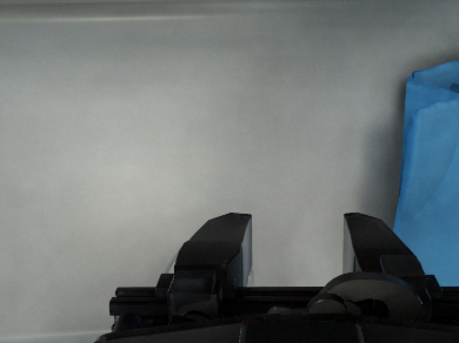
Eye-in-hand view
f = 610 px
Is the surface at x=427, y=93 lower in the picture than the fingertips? No.
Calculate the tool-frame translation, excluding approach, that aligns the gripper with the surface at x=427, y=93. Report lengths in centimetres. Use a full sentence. The sideways and vertical offset from the gripper's axis to the surface at x=427, y=93 is 4.9 centimetres right and 4.6 centimetres up.
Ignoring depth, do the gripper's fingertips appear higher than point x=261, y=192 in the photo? No.
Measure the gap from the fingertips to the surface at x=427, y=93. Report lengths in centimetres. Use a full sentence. The straight-line distance between the gripper tips and the surface at x=427, y=93 is 7.6 centimetres.
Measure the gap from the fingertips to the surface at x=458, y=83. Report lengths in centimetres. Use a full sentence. The straight-line distance between the gripper tips and the surface at x=458, y=83 is 8.8 centimetres.
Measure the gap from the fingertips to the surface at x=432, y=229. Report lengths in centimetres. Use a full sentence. The straight-line distance between the gripper tips and the surface at x=432, y=229 is 5.5 centimetres.
